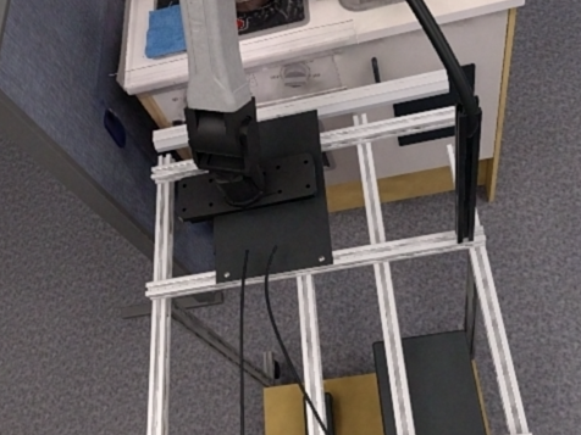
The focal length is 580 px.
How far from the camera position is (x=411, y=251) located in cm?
73.9

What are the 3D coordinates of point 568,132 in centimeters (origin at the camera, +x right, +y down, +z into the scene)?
(70.9, -21.7, 147.8)

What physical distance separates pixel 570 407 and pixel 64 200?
4.856 feet

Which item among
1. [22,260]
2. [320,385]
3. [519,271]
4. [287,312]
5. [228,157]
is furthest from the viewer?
[22,260]

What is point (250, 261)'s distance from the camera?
31.01 inches

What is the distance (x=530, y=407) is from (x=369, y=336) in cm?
38.1

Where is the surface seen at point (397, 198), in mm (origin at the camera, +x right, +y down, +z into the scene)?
(276, -49, 1500)

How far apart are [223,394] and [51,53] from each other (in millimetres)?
829

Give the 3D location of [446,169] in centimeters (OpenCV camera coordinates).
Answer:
(37.6, -11.3, 140.1)

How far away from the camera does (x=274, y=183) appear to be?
81.8cm

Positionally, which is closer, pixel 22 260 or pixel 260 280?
pixel 260 280

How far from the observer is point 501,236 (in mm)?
1391

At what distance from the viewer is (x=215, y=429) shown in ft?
4.409

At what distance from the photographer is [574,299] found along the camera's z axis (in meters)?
1.278

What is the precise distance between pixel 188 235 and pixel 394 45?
676mm

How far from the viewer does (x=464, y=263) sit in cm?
138.2

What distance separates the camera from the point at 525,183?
1.441 m

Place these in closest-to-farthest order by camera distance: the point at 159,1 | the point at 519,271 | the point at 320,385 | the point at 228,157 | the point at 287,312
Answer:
the point at 320,385, the point at 228,157, the point at 159,1, the point at 519,271, the point at 287,312

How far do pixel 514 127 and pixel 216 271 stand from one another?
1.050 meters

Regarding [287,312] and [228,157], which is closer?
[228,157]

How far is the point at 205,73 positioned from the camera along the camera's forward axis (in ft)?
2.248

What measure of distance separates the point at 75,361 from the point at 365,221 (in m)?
0.841

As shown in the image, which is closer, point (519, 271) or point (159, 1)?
point (159, 1)
